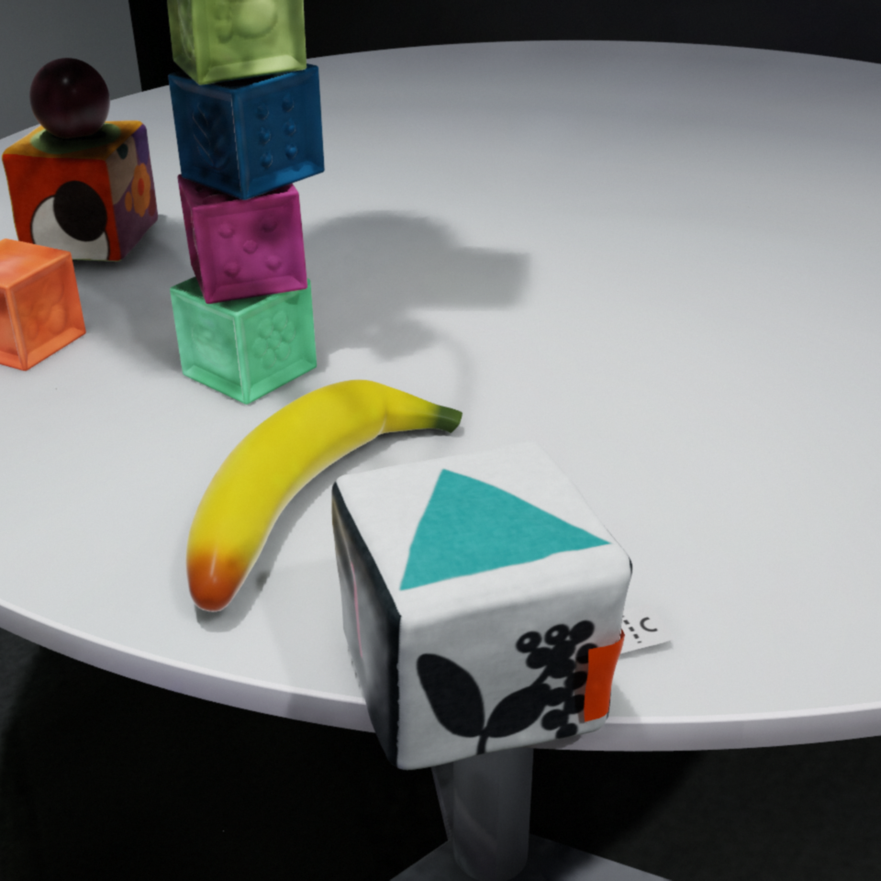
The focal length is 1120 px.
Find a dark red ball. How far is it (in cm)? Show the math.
Position in the image: (55, 94)
Endpoints: (29, 98), (110, 98)
Size in the image = 110 − 29 = 81 px
Actual size ≈ 5.2 cm
Distance = focal length × actual size ÷ size in the image = 1120 × 5.2 ÷ 81 = 71.9 cm
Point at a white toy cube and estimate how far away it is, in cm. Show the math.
Position in the image: (533, 630)
Endpoints: (469, 452), (532, 745)
Size in the image = √((532 − 469)² + (745 − 452)²) = 300 px
Actual size ≈ 10.1 cm
Distance = focal length × actual size ÷ size in the image = 1120 × 10.1 ÷ 300 = 37.7 cm
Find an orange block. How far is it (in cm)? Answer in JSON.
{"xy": [20, 300], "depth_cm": 63.3}
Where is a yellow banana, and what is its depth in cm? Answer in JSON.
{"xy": [210, 567], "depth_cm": 43.7}
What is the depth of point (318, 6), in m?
1.689
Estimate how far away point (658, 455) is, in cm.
52.9
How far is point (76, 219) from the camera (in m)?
0.752
